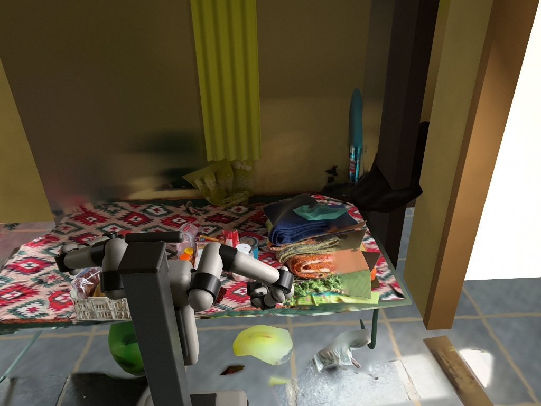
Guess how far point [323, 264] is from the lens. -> 1.98 meters
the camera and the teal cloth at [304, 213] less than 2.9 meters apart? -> yep
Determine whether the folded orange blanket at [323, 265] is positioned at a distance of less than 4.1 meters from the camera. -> yep
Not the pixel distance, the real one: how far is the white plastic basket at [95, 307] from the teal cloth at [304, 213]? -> 1.08 meters
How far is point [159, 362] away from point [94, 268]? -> 0.88 meters
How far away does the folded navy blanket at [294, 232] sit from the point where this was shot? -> 2.08 meters
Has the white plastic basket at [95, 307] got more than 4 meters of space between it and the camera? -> nope
